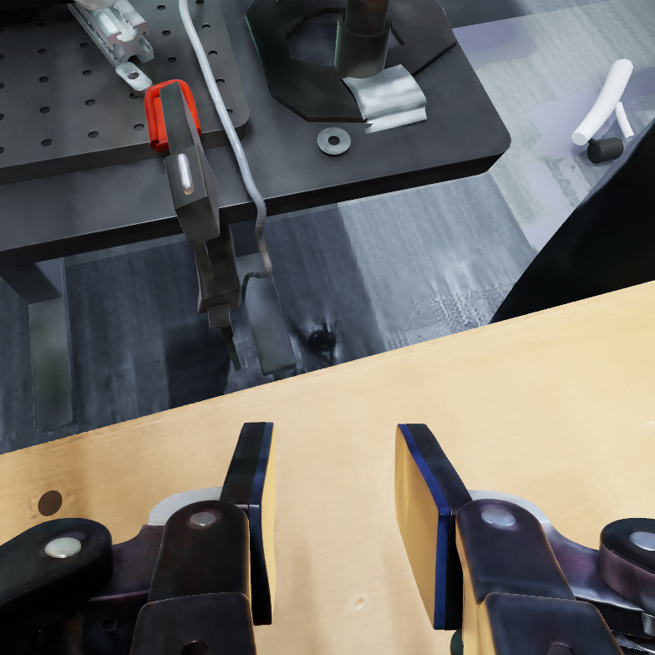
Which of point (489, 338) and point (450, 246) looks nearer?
point (489, 338)

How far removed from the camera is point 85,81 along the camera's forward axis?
0.308m

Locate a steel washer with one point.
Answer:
(337,134)

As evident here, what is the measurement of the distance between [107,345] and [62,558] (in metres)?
1.156

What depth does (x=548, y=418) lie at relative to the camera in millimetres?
236

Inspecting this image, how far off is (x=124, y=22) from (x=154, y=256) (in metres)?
0.975

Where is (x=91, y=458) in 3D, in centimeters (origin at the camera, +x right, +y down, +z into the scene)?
(-9.5, 5.2, 21.8)

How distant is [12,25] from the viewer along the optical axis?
1.063 ft

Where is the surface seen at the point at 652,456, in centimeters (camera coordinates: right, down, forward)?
(13.3, 5.2, 23.2)

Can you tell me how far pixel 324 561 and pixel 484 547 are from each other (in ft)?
0.486

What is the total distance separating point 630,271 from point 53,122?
2.471ft

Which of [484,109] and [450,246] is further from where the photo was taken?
[450,246]

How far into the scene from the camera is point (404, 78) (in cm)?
32.8

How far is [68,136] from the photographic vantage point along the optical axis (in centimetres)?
29.0

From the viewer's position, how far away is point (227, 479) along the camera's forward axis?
0.315ft

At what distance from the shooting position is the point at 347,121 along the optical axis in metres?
0.320

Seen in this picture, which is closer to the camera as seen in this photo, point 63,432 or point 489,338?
point 489,338

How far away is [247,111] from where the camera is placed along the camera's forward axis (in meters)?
0.304

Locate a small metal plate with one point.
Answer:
(127, 68)
